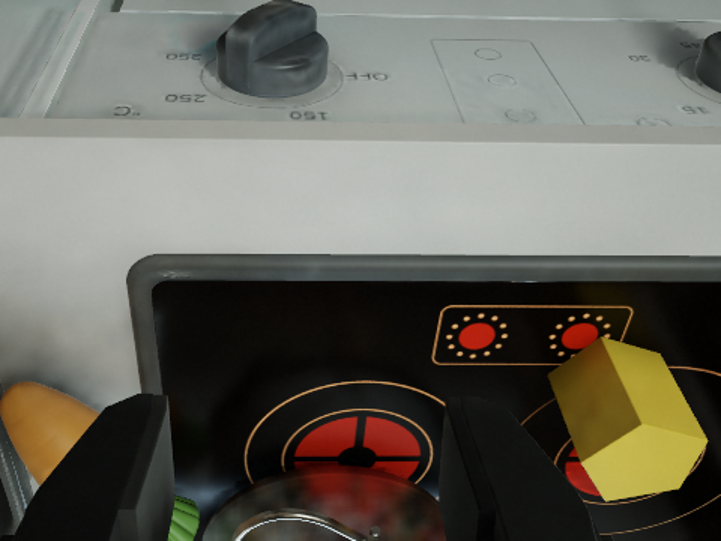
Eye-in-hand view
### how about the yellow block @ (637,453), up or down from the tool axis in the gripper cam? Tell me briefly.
Move down in the image.

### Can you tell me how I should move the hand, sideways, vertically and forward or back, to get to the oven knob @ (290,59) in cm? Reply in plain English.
0.4 cm left, 5.3 cm up and 14.7 cm forward in the gripper frame.

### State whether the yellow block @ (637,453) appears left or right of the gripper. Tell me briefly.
Going by the photo, right.

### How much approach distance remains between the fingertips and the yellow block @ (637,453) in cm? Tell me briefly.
8.4 cm.

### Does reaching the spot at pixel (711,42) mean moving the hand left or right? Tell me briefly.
Right, no doubt.

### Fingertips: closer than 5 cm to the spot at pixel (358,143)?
Nope

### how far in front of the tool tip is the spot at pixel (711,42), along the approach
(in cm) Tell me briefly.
About 17.2 cm, forward only.

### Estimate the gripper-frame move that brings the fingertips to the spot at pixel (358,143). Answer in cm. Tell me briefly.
It's 1.7 cm right, 3.6 cm up and 10.0 cm forward.

